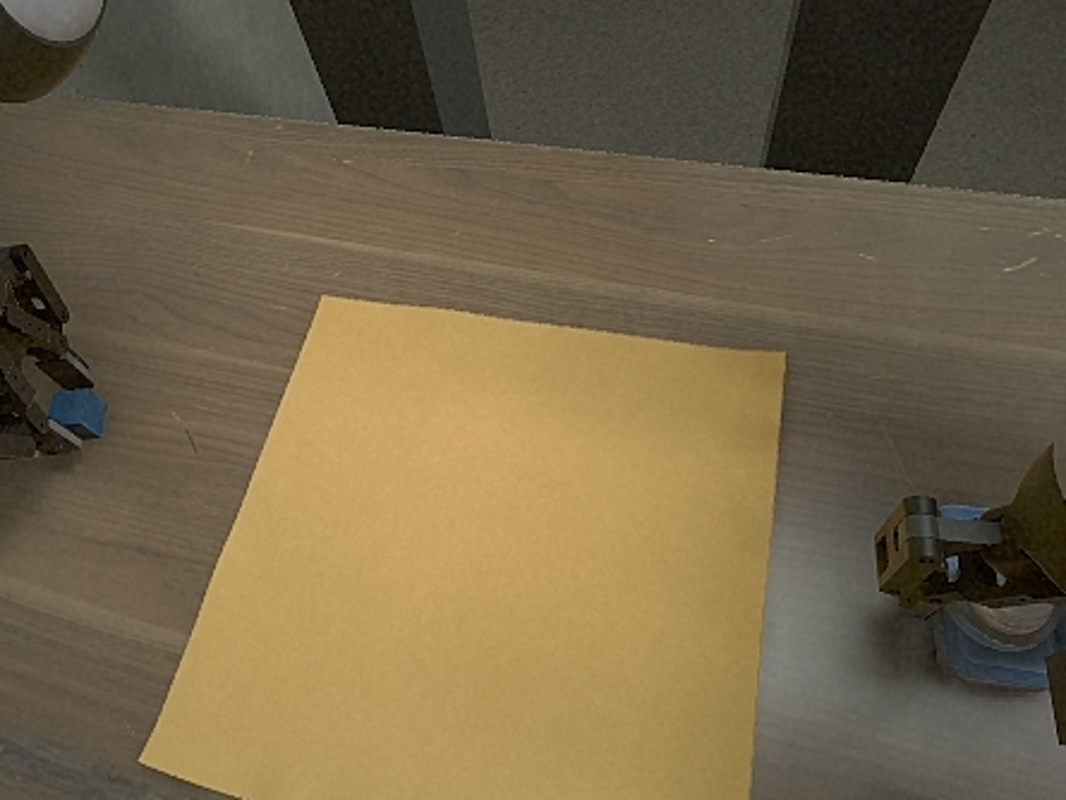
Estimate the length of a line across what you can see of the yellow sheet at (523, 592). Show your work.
Real size ≈ 30.2 cm
Endpoints: (220, 555), (764, 623)
Size in pixels = √((764 − 220)² + (623 − 555)²) = 548 px
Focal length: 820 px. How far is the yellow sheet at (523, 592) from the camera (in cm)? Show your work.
Depth = focal length × real size ÷ size in pixels = 820 × 30.2 ÷ 548 = 45.2 cm
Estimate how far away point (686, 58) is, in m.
1.819
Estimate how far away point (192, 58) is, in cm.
140.5
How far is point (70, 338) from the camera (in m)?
0.597
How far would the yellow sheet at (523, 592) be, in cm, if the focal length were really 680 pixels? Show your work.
Depth = focal length × real size ÷ size in pixels = 680 × 30.2 ÷ 548 = 37.5 cm
